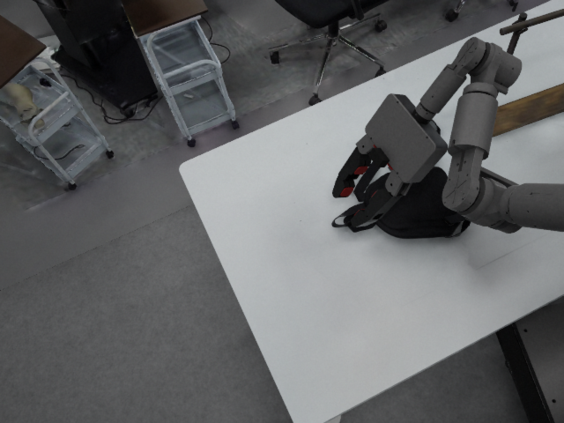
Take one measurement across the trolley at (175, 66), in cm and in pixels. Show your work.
Actual size ≈ 27.8 cm
Edge pixels: (155, 74), (213, 52)
Apparent size = sqrt((213 - 155)^2 + (74 - 52)^2) = 62 px
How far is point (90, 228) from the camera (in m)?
2.273
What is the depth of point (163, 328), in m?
2.016
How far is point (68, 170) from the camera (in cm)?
236.2
